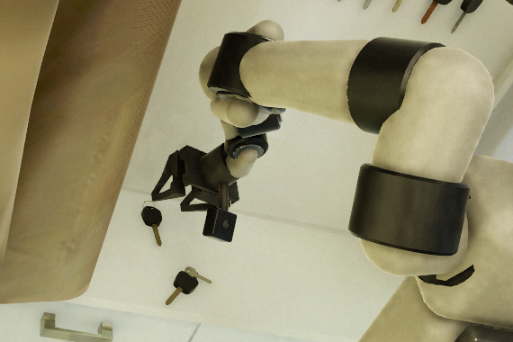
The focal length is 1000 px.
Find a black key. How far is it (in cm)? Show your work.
Pixel: (188, 284)
Edges: (178, 272), (189, 294)
Span in pixels = √((189 - 178)² + (294 - 272)²) = 25 px
Real span ≈ 3.6 cm
Distance = focal length · real span / span in pixels = 1000 · 3.6 / 25 = 144.0 cm
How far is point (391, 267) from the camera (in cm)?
84.8
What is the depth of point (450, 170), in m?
0.83
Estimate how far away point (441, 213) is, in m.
0.82
